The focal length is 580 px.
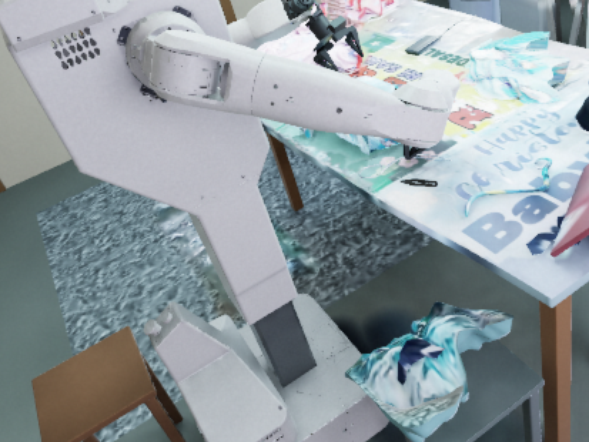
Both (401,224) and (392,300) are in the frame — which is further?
(401,224)

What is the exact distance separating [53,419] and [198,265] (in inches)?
45.51

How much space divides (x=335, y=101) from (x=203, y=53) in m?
0.24

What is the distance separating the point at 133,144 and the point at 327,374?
947 millimetres

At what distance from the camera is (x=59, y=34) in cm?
102.9

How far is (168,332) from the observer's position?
60.52 inches

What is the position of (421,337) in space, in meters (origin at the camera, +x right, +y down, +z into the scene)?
(0.309, 0.280, 1.421)

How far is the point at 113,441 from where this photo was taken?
2151mm

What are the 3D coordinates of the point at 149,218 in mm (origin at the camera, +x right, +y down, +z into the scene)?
(-766, -17, 3194)

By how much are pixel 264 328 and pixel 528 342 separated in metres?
0.93

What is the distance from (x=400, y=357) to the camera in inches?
53.48

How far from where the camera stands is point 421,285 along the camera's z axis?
2.29 meters

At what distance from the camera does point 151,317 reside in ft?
8.49

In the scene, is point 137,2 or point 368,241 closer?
point 137,2

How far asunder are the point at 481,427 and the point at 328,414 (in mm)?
497

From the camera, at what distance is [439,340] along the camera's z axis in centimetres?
137.9

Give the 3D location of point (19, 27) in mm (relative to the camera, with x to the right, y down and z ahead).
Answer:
(-453, -321, 988)

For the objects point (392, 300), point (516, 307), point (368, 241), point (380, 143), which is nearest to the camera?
point (380, 143)

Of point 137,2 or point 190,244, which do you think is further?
point 190,244

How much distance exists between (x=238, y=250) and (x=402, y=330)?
939mm

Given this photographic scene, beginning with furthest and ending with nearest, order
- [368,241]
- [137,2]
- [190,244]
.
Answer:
[190,244] → [368,241] → [137,2]

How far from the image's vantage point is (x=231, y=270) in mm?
1471

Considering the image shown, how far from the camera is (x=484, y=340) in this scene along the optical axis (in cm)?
138.5
